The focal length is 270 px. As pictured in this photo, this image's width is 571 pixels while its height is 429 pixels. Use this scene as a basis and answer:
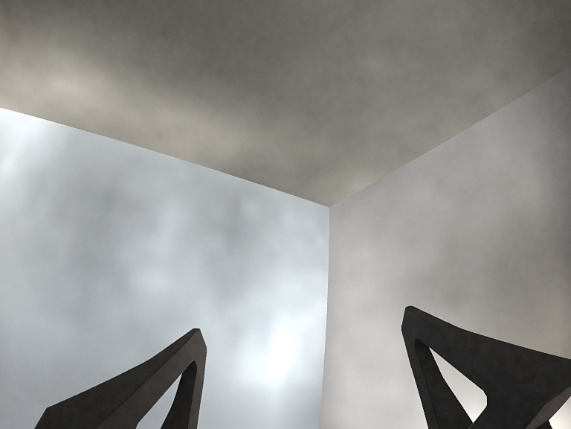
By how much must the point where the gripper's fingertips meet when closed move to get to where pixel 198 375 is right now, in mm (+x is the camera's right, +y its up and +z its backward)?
(-44, -16, 12)

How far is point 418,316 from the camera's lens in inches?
3.60

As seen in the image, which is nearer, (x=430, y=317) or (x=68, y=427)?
(x=68, y=427)

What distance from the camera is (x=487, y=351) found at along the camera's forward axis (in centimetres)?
5.4

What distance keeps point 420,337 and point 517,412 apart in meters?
0.054

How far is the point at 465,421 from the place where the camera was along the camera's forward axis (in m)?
0.065

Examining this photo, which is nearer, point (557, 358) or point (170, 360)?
point (557, 358)

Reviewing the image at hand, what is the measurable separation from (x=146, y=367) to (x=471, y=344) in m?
0.099

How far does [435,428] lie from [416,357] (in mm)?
31

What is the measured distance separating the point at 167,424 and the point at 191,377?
2.3 cm

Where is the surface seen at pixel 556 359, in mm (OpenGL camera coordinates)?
(67, -36, -37)

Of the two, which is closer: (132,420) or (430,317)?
(132,420)

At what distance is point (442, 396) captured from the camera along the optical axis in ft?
0.246

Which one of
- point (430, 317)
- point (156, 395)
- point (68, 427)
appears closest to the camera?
point (68, 427)

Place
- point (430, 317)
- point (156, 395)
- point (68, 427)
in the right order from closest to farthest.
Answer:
point (68, 427) < point (156, 395) < point (430, 317)

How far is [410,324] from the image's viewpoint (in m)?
0.098

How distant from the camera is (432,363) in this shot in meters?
0.086

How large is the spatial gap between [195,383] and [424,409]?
92 mm

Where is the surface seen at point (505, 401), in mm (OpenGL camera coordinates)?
(53, -45, -39)

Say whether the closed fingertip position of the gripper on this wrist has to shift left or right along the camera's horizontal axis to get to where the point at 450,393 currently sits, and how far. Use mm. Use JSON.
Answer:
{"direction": "right", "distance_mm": 55}

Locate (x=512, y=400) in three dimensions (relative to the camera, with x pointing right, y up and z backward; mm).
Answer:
(53, -43, -37)

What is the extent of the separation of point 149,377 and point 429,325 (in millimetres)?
93

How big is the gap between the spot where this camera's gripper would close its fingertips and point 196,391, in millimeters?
52

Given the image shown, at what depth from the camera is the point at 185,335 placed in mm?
98

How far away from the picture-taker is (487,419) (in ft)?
0.143

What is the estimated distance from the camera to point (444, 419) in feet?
0.223
